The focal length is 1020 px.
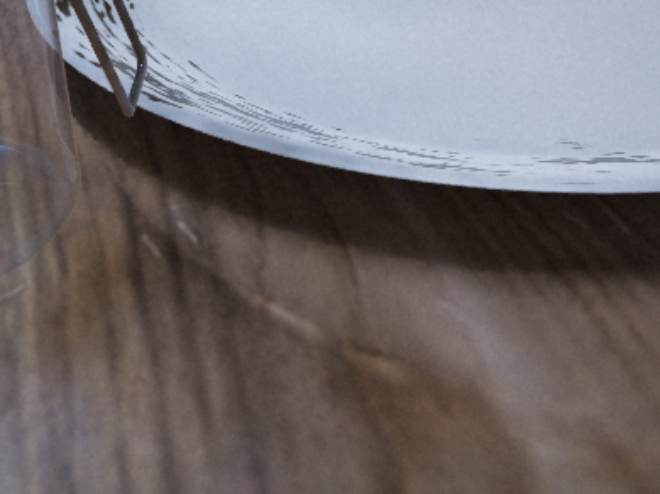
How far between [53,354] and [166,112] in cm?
5.9

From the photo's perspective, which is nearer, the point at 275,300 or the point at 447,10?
the point at 275,300

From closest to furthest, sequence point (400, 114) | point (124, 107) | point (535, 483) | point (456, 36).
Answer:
point (535, 483), point (124, 107), point (400, 114), point (456, 36)

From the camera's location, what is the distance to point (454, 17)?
0.929 ft

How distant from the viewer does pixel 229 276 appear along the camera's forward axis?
188mm

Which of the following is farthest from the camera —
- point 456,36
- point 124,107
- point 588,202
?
point 456,36

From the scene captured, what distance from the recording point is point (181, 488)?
5.74 inches

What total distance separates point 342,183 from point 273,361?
58 mm

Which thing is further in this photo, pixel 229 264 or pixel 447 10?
pixel 447 10

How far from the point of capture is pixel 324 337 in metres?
0.173

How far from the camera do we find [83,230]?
200 millimetres

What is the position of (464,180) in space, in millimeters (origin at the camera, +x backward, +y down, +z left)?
(-184, -12, -24)

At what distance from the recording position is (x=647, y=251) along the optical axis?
0.195 metres

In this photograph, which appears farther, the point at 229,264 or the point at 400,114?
the point at 400,114

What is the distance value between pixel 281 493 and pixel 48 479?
0.034 metres

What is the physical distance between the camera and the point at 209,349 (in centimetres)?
17.1

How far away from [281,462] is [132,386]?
0.096 ft

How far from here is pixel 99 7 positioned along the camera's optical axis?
266 mm

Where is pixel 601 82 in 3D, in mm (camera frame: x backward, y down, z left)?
(-249, -41, -67)

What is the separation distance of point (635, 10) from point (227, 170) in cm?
13.9

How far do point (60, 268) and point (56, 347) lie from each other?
0.076 ft

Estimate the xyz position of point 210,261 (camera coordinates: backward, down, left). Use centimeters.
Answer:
(-19.1, 0.3, 2.2)

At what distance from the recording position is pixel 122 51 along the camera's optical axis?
24.2 cm
